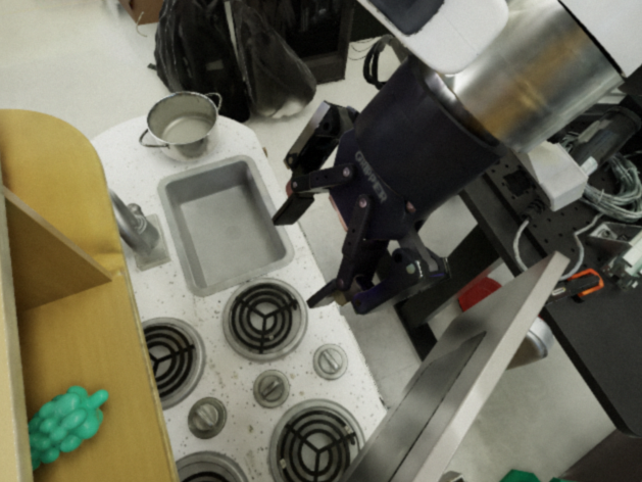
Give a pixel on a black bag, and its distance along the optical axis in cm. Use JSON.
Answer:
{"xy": [286, 83], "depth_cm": 134.8}

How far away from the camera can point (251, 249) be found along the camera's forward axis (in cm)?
71.7

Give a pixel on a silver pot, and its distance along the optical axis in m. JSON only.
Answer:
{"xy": [194, 112], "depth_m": 0.756}

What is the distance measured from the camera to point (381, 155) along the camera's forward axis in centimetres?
19.5

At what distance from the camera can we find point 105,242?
0.371 metres

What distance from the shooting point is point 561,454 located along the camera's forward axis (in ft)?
3.422

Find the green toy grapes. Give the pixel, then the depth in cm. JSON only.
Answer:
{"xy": [51, 430], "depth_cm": 26.7}

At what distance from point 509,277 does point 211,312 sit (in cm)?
106.7

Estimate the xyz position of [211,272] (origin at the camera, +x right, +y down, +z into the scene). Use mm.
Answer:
(-203, 58, 691)

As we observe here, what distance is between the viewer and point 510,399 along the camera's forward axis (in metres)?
1.100

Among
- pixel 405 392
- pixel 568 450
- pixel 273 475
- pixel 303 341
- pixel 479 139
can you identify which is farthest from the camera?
pixel 568 450

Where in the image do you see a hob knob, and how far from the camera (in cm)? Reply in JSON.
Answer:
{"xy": [334, 365], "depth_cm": 54.7}

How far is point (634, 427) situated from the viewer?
423 mm

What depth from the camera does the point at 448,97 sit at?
17.3 cm

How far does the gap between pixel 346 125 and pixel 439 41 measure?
0.348 feet

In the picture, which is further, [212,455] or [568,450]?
[568,450]

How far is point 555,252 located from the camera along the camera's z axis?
0.695 feet

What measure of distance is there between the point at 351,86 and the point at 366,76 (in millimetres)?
1426

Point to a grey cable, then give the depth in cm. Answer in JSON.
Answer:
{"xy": [631, 178], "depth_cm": 54.2}

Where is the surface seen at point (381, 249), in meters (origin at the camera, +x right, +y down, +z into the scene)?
(0.041, 0.006, 0.254)

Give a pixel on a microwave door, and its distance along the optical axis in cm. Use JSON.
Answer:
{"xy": [474, 353], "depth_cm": 21.0}

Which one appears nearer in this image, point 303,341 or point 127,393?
point 127,393

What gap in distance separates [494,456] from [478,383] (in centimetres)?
108.4
